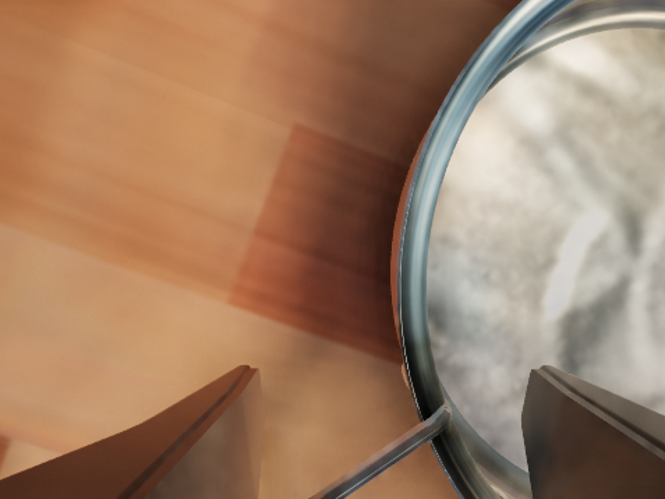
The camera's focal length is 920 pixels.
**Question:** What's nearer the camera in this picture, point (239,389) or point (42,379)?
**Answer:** Point (239,389)

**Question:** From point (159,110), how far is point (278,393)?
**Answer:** About 4.7 cm

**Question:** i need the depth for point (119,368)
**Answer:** About 14.1 cm

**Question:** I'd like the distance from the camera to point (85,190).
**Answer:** About 13.9 cm

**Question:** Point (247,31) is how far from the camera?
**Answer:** About 14.1 cm

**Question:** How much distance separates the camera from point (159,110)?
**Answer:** About 14.0 cm

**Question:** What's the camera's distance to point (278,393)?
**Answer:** About 14.5 cm

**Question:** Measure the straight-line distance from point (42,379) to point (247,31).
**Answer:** About 6.1 cm

